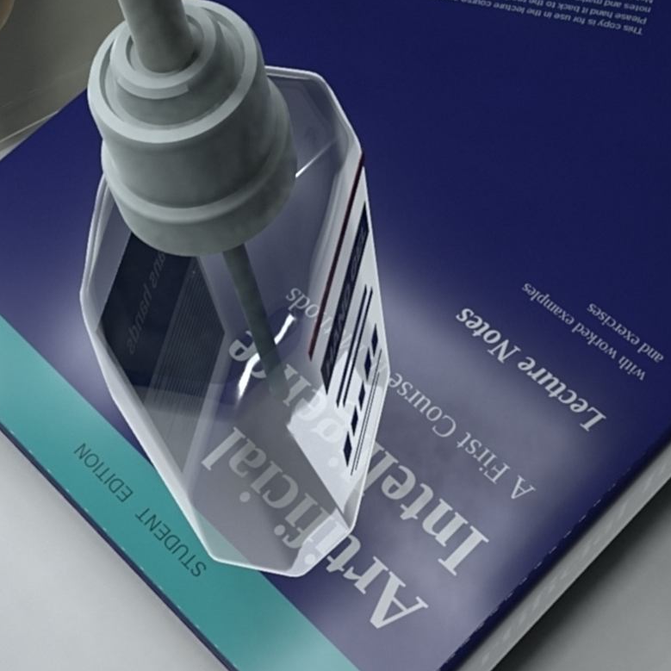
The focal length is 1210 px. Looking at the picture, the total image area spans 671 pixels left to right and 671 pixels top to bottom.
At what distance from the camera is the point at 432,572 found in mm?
268

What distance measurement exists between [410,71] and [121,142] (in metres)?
0.182

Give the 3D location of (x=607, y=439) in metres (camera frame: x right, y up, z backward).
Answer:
(0.063, -0.024, -0.279)

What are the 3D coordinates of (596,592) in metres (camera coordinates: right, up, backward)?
(0.066, -0.065, -0.307)

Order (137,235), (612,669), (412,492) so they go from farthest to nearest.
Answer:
1. (612,669)
2. (412,492)
3. (137,235)

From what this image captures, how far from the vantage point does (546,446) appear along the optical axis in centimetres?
27.9

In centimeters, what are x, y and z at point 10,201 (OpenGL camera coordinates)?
(-8.8, 3.6, -32.6)

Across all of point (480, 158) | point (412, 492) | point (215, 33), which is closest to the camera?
point (215, 33)

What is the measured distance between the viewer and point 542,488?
0.901ft

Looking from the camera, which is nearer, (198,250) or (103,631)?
(198,250)

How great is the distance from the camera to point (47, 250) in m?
0.318

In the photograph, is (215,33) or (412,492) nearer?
(215,33)

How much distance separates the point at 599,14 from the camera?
339mm

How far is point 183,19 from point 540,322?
0.156 m

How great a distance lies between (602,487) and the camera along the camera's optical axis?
0.897ft

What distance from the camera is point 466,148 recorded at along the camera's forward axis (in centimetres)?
32.1

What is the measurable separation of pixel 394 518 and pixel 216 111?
5.30 inches

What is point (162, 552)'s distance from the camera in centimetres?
27.5

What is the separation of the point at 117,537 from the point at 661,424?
12.9 centimetres

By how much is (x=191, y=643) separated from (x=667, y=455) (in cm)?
12.9

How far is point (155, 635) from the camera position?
31.2cm

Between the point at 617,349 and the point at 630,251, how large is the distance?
1.09 inches

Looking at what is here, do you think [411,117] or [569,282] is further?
[411,117]
